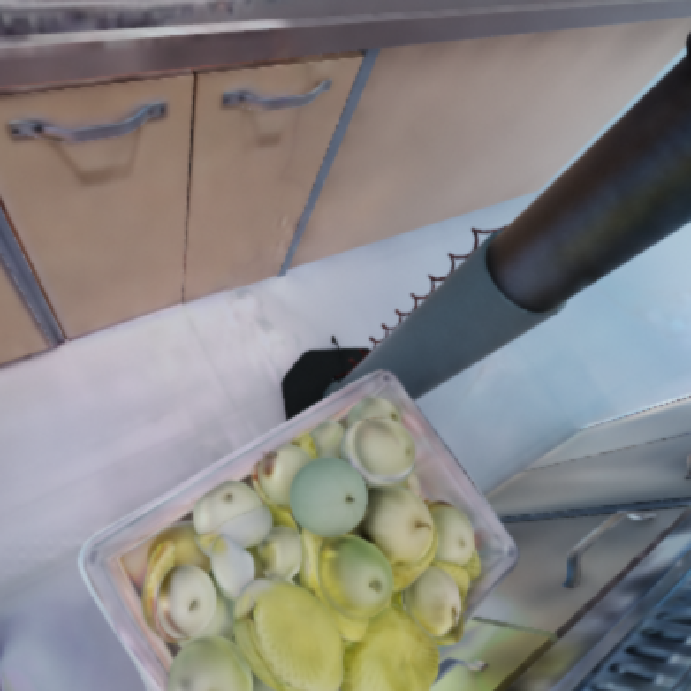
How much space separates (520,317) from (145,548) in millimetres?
711

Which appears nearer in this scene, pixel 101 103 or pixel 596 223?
pixel 596 223

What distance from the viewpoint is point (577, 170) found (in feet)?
2.159

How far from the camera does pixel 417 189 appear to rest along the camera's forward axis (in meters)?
1.682

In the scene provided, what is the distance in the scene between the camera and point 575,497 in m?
1.065

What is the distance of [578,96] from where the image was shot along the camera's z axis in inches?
69.51

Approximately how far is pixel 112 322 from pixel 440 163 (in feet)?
3.943

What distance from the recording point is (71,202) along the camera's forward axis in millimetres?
821

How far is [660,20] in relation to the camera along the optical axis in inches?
64.07

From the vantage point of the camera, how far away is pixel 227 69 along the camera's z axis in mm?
815

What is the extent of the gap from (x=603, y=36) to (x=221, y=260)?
4.198 feet

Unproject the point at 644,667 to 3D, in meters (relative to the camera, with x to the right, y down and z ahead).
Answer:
(0.320, 0.364, 0.483)

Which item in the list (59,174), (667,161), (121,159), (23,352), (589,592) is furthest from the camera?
(23,352)

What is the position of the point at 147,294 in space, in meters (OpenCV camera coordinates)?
(-0.608, -0.136, 1.219)

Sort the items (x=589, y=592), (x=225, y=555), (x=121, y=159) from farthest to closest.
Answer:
(x=121, y=159) > (x=589, y=592) > (x=225, y=555)

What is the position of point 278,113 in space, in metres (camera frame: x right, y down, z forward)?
(-0.165, -0.469, 0.966)

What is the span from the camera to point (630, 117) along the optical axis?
1.982 feet

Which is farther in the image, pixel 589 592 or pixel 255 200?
pixel 255 200

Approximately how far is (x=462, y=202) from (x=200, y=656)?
1947mm

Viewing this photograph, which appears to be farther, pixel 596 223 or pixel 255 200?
pixel 255 200

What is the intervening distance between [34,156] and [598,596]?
1.125 meters

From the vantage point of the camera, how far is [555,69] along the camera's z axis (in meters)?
1.519

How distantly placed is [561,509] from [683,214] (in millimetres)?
688
